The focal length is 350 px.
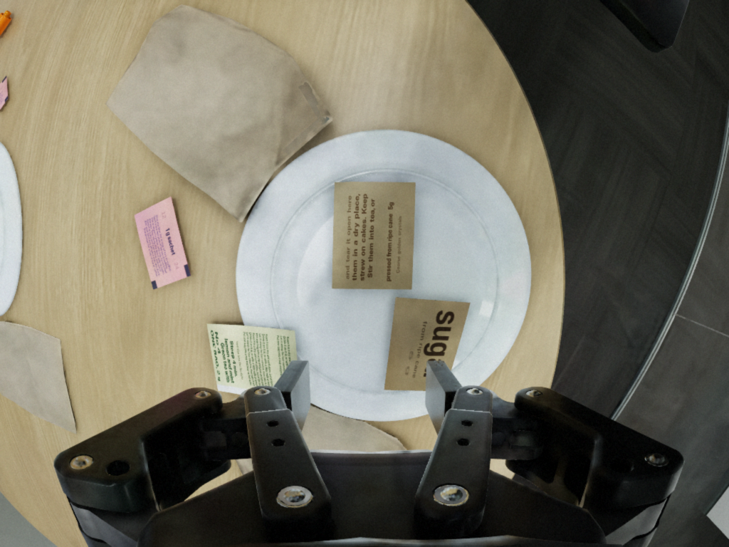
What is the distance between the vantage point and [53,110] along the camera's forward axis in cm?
18.9

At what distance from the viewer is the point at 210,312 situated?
217 millimetres

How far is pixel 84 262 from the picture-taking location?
0.21 m

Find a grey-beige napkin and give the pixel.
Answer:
(231, 111)

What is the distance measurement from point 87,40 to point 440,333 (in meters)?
0.36

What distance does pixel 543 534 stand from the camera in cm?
4.1

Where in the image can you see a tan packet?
[382,240]

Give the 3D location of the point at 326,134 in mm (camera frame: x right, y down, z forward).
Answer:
(-23, -83, 198)

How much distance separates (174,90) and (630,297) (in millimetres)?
1312

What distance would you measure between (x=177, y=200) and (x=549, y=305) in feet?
0.85

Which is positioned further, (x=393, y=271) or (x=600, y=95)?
(x=600, y=95)

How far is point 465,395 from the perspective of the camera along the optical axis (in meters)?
0.10

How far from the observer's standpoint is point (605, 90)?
0.84m

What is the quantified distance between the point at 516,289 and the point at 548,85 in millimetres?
976

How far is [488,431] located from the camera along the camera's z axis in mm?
69

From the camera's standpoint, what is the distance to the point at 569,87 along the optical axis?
0.85 meters

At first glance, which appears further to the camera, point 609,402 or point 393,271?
point 609,402

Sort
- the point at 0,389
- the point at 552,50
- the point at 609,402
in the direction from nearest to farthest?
the point at 0,389 < the point at 552,50 < the point at 609,402

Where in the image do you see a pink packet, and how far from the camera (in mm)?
(160,256), 206 mm

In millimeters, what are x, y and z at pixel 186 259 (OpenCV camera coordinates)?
(-117, -9, 211)
